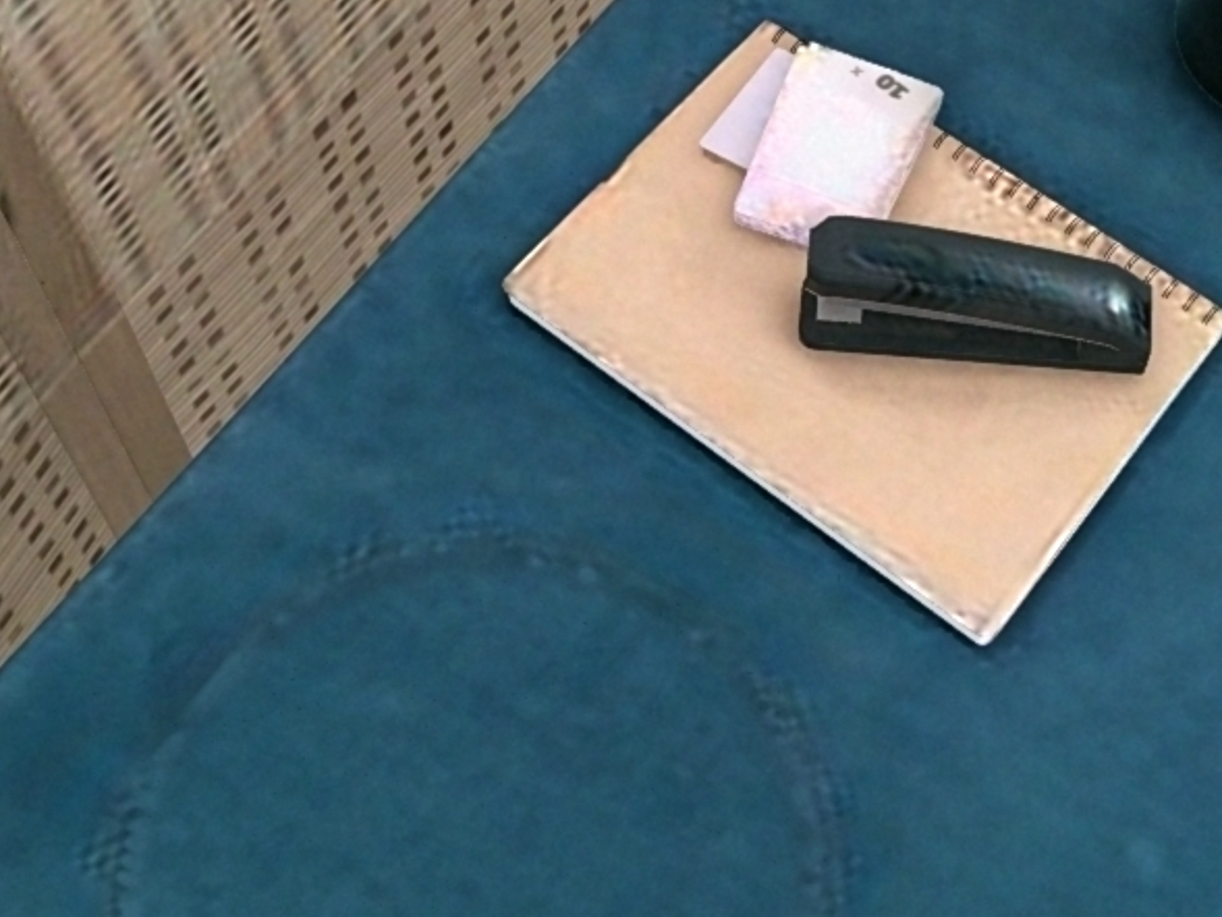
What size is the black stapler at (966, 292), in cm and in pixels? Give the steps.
Physical span ≈ 12.2 cm
Edge pixels: (803, 280), (1151, 307)
Span in the image = √((1151 - 803)² + (307 - 280)²) = 349 px
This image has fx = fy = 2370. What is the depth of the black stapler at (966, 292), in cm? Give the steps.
Depth = focal length × physical span / span in the image = 2370 × 12.2 / 349 = 82.8 cm
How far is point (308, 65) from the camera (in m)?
1.19
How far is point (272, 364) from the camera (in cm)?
134.6
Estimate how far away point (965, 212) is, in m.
0.86
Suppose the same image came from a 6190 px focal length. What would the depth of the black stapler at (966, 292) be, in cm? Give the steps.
Depth = focal length × physical span / span in the image = 6190 × 12.2 / 349 = 216.4 cm
